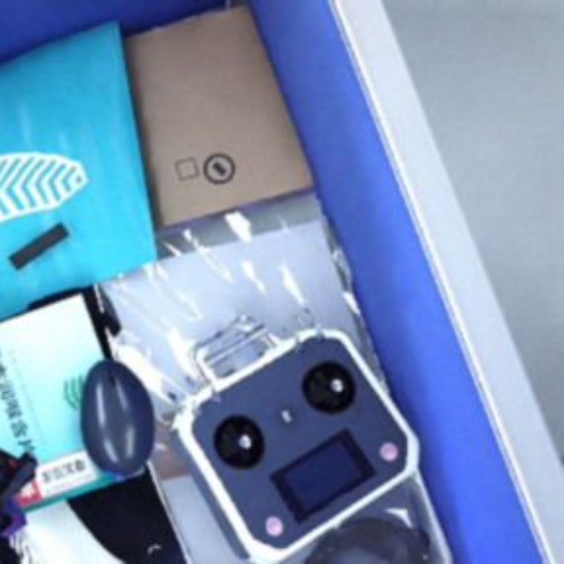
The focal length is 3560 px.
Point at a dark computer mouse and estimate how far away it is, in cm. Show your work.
Location: (122, 423)
Edges: (118, 362), (118, 477)
Span in the image = 477 - 362 = 115 px
True span ≈ 8.9 cm
Depth = focal length · true span / span in the image = 3560 · 8.9 / 115 = 275.5 cm
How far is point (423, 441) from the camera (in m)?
2.781
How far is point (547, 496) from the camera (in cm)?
239.9
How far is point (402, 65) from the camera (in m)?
2.472
